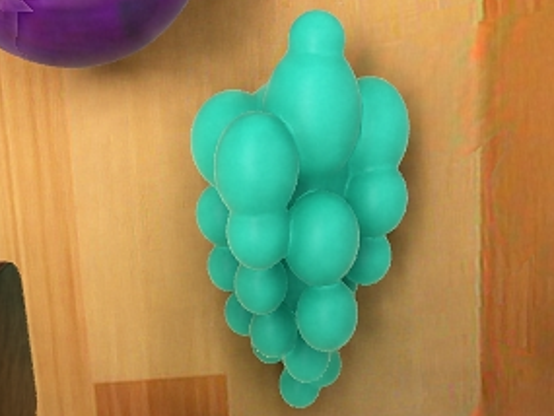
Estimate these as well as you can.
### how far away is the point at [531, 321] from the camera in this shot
16.3 centimetres

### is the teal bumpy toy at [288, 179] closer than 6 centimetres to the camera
Nope

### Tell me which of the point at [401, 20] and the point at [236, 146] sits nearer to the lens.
The point at [236, 146]

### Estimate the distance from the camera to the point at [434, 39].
15.3 centimetres

